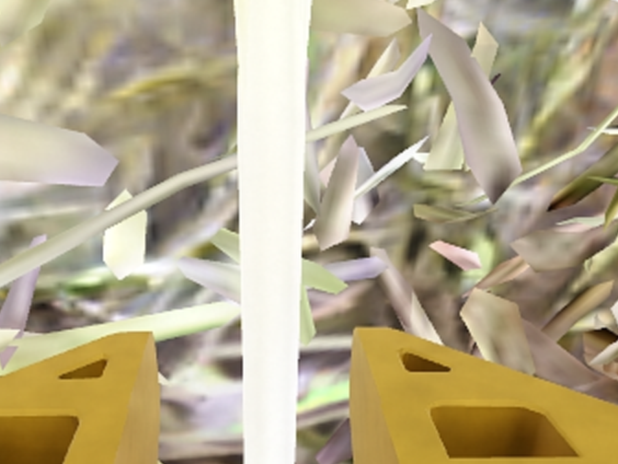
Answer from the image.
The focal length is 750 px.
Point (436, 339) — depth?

202 millimetres

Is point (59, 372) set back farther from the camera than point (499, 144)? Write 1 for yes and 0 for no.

0

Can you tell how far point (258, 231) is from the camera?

93 millimetres

